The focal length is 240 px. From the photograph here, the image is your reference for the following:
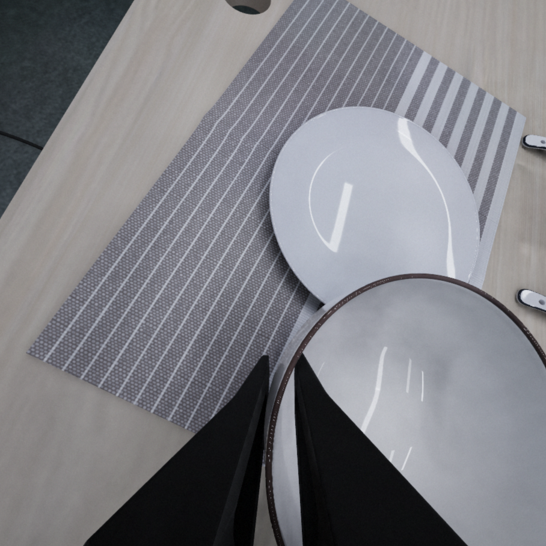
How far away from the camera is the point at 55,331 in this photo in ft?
0.538

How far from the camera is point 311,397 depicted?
0.068 m

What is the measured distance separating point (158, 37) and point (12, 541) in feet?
1.261

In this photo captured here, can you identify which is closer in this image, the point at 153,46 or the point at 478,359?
the point at 478,359

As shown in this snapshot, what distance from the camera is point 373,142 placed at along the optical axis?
0.221m

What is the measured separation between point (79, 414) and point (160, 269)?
0.347ft

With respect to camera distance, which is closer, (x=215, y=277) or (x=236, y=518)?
(x=236, y=518)

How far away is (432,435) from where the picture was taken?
0.124m

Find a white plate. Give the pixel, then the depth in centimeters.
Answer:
(337,168), 21.0 centimeters

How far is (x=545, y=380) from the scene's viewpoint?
9.1cm

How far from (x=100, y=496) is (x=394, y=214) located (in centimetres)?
29.9

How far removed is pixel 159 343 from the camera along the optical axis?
17.2 cm

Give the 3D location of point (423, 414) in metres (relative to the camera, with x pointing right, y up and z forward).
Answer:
(0.084, -0.078, 0.129)

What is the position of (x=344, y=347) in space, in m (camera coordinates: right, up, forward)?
(0.041, -0.043, 0.136)

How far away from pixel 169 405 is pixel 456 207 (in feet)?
0.977

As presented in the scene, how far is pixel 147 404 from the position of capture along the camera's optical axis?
0.538 ft

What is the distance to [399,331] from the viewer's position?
13.4cm

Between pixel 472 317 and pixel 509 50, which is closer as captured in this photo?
pixel 472 317
